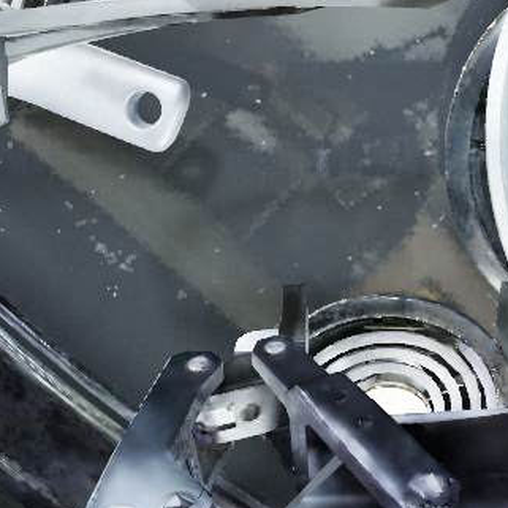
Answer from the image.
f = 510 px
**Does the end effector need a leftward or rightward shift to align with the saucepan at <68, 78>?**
Left for the saucepan at <68, 78>.

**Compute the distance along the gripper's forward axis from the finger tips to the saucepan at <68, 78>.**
The saucepan at <68, 78>: 35 mm.

